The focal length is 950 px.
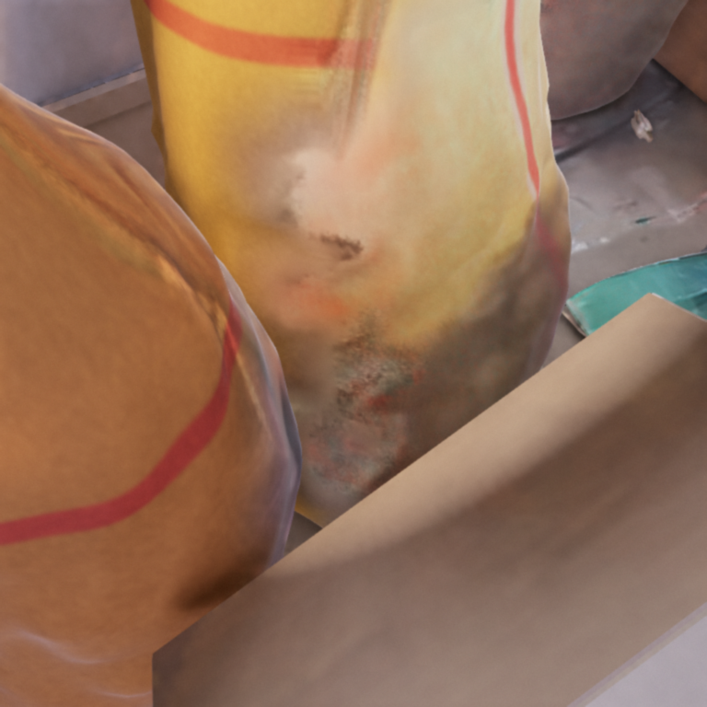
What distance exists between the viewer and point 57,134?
48.7cm

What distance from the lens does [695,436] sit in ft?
1.402

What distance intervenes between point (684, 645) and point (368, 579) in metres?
0.175

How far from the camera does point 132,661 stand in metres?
0.614

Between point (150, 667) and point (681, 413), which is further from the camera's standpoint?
point (150, 667)

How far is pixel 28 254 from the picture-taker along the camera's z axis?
0.446 meters

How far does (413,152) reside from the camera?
69.2 centimetres

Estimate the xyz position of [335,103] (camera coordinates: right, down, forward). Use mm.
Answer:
(-12, -172, 659)

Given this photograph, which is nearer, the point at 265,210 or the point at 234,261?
the point at 265,210

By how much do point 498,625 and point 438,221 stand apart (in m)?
0.401

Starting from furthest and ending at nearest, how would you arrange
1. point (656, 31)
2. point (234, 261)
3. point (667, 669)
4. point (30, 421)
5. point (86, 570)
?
point (656, 31)
point (234, 261)
point (86, 570)
point (30, 421)
point (667, 669)

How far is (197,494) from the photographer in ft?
1.793

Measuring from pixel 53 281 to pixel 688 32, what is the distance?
1.188m

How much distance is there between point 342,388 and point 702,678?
52.1cm

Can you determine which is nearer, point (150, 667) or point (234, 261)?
point (150, 667)

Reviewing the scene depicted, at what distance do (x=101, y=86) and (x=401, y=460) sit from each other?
458mm

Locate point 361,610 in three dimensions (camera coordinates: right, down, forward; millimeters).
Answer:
(4, 126, 467)

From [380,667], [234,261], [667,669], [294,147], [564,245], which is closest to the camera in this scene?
[667,669]

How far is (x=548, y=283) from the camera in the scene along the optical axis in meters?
0.857

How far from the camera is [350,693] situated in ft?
1.390

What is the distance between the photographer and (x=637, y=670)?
34.9cm

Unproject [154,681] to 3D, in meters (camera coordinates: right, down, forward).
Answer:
(-0.109, 0.180, 0.524)

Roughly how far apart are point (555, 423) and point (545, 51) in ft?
2.900
